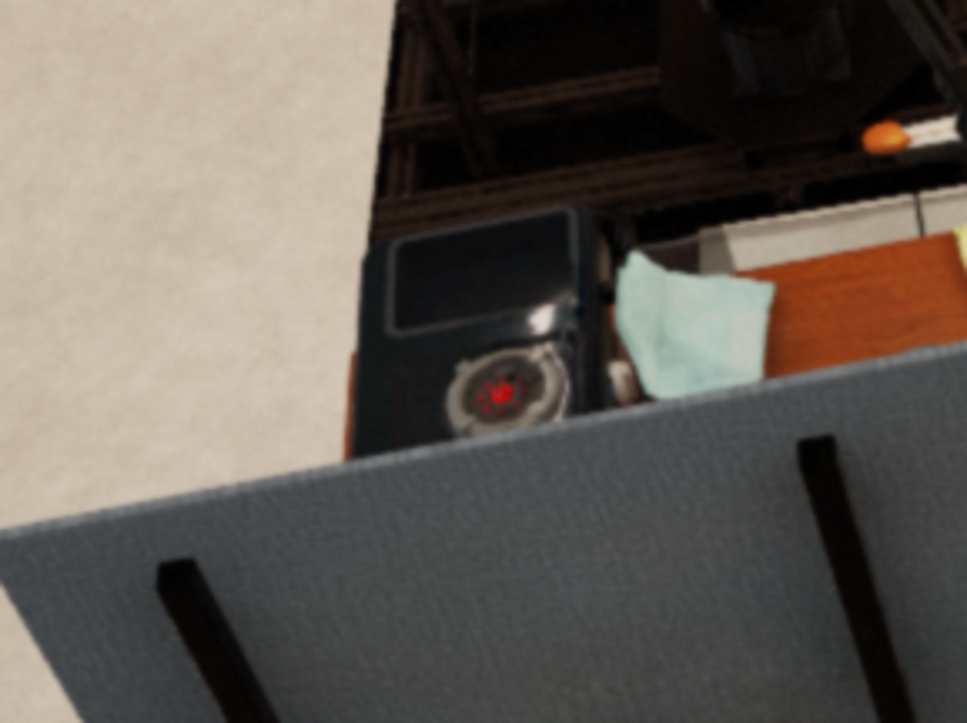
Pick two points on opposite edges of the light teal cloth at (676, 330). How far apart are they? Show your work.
Real size: about 10.5 cm
Endpoints: (615, 321), (765, 344)
Apparent size = sqrt((765 - 615)^2 + (344 - 321)^2) = 152 px
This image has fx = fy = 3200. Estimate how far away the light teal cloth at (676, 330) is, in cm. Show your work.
Depth = focal length * real size / apparent size = 3200 * 10.5 / 152 = 221.1 cm
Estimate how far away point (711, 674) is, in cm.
190.1
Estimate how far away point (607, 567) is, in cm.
183.1
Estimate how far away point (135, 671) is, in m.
1.876
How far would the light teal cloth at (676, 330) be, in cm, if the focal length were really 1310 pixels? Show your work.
Depth = focal length * real size / apparent size = 1310 * 10.5 / 152 = 90.5 cm
